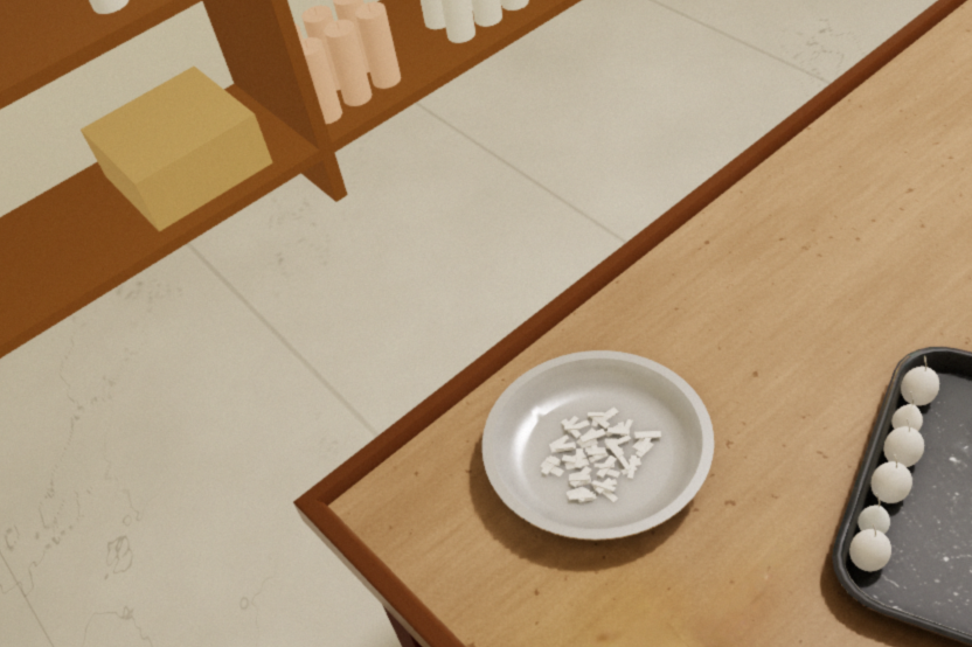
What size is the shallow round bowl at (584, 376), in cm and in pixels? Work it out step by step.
Physical span ≈ 20.9 cm
Edges: (482, 445), (713, 445)
Span in the image = 713 − 482 = 231 px
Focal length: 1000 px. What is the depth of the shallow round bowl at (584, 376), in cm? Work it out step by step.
Depth = focal length × physical span / span in the image = 1000 × 20.9 / 231 = 90.5 cm
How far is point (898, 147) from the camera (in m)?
1.13
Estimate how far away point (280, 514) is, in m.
1.61
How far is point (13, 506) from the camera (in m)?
1.71
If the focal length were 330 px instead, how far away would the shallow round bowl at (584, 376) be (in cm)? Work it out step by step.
Depth = focal length × physical span / span in the image = 330 × 20.9 / 231 = 29.9 cm
